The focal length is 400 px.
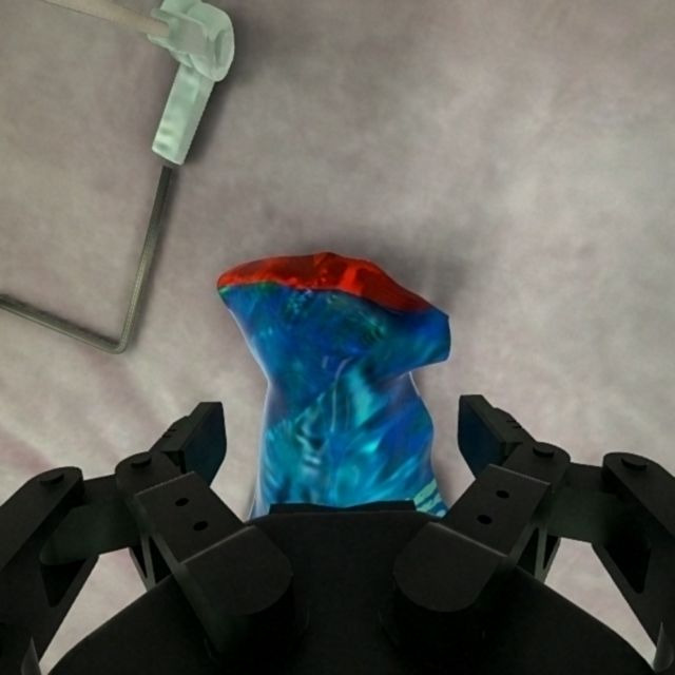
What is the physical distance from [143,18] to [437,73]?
0.12 metres

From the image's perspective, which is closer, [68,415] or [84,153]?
[84,153]

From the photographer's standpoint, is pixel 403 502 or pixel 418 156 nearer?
pixel 403 502

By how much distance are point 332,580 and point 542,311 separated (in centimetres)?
17.3

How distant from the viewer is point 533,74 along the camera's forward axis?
0.562 feet

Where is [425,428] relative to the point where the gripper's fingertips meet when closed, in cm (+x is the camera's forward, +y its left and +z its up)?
(2.4, -3.7, -1.0)

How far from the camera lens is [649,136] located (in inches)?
6.96

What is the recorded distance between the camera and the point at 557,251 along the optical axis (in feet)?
0.62

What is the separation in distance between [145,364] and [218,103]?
0.13 meters

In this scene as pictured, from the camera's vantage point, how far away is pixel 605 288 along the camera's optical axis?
0.19 m

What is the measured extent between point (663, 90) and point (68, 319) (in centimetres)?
29.1

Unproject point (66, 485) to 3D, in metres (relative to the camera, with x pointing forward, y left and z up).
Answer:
(0.093, 0.062, -0.034)

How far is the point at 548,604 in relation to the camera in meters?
0.06

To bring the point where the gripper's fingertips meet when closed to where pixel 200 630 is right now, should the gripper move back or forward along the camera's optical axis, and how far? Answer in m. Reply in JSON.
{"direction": "back", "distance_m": 0.094}

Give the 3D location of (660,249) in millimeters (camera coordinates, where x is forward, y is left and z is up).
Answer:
(188, -151, 41)

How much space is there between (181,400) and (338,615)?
17.0 cm

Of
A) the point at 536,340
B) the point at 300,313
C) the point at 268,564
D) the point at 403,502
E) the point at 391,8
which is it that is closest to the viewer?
the point at 268,564

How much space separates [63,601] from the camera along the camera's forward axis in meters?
0.09

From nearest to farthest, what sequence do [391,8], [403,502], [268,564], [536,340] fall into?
[268,564] < [403,502] < [391,8] < [536,340]

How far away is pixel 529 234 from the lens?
18.7cm

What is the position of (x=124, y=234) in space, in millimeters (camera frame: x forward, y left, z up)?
(189, 100, 48)

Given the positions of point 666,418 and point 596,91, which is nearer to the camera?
point 596,91

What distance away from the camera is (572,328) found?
0.650 ft

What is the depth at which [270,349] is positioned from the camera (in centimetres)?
14.7

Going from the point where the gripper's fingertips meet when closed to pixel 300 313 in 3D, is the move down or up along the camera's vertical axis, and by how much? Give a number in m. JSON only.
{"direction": "up", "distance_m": 0.038}

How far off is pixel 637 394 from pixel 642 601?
15.8 cm

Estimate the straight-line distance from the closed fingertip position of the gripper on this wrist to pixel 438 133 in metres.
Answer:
0.13
